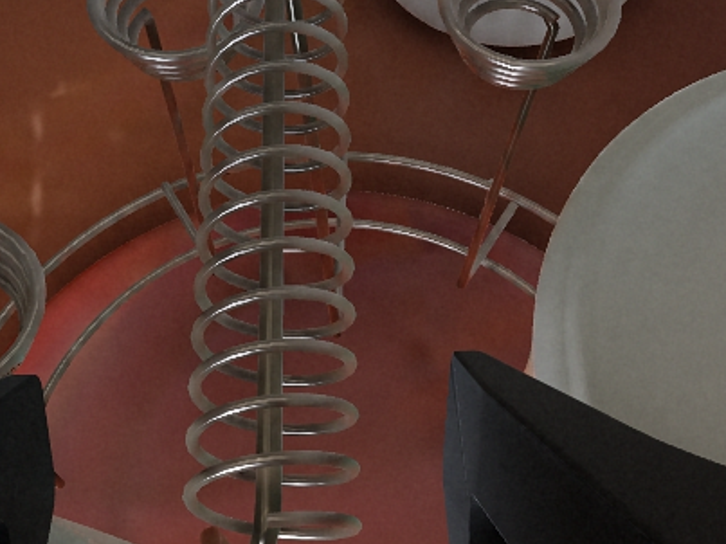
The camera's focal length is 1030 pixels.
depth to the spot at (x=552, y=366) (mm): 124
point-to-point distance the spot at (x=157, y=213)–the spot at (x=436, y=316) (mm): 84
the spot at (x=390, y=436) to the spot at (x=552, y=366) straight line (mm): 136
farther-by the spot at (x=390, y=436) vs the spot at (x=278, y=119) (mm): 150
sensor-to-spot at (x=157, y=213) distance (mm): 287
